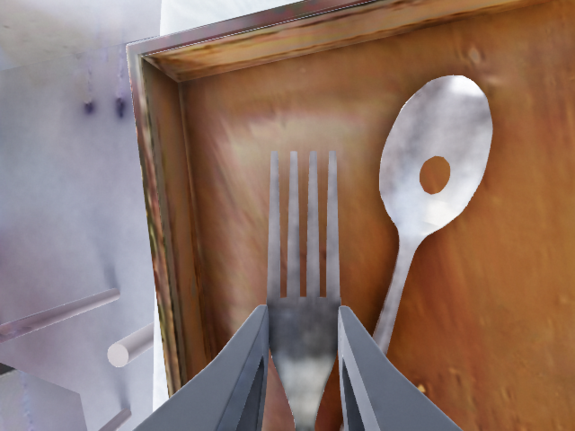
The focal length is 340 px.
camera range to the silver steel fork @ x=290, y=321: 0.111 m
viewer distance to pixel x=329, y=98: 0.137 m
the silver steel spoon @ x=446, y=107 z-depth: 0.123 m
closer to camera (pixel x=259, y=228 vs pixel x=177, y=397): Pixel x=177, y=397
